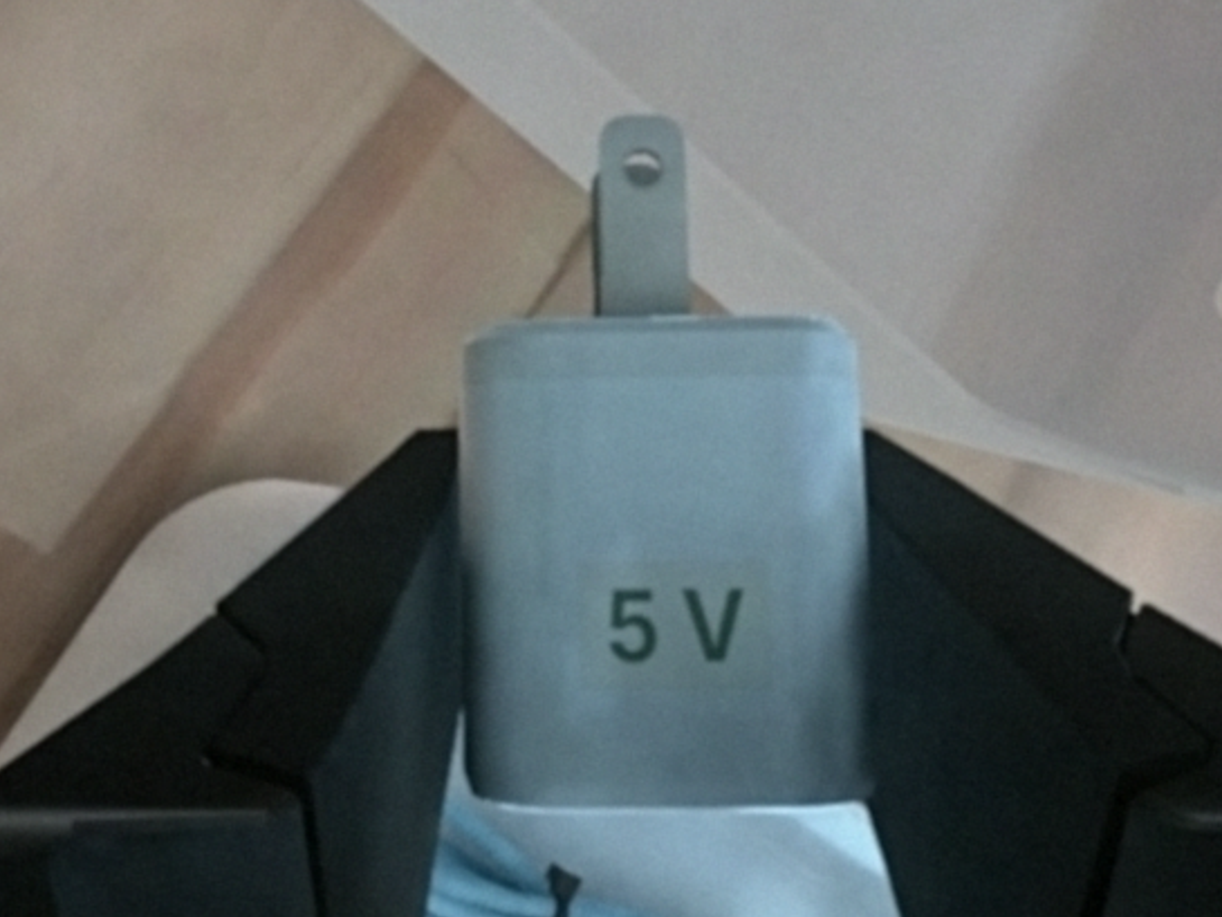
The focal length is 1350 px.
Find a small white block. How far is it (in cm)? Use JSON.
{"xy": [662, 584], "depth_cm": 8.5}
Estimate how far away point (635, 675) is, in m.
0.085
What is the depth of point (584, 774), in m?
0.084
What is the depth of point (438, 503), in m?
0.095
